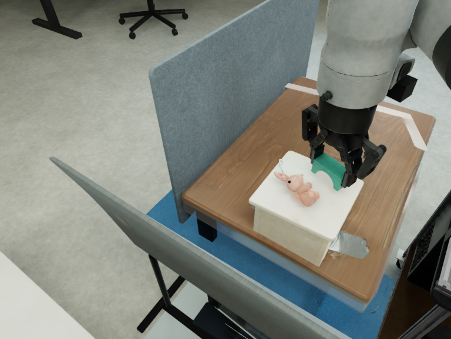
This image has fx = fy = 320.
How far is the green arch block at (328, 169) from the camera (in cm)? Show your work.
Physical size ~ 5.8 cm
Endpoints: (314, 158), (342, 179)
Size in the image = sqrt((342 - 314)**2 + (179 - 158)**2) = 35 px
Distance from the camera = focal length * physical size / size in the image = 320 * 5.8 / 35 = 53.0 cm
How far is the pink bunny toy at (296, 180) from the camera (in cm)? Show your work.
Physical size ~ 3.4 cm
Endpoints: (288, 189), (303, 174)
Size in the image = sqrt((303 - 288)**2 + (189 - 174)**2) = 21 px
Distance from the camera = focal length * physical size / size in the image = 320 * 3.4 / 21 = 51.8 cm
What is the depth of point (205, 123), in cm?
67.2
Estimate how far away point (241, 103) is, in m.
0.774
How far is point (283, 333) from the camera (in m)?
0.615
